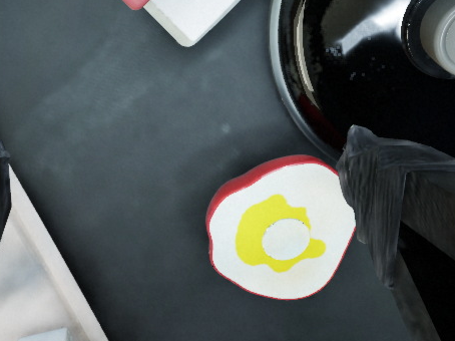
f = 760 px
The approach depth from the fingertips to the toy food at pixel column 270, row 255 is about 0.074 m.
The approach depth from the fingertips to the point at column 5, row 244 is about 0.096 m.
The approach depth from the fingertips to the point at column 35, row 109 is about 0.110 m.
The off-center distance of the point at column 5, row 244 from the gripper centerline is 0.057 m left.
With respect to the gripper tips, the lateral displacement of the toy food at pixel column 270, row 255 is 0.040 m right.
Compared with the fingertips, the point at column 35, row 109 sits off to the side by 0.042 m left.
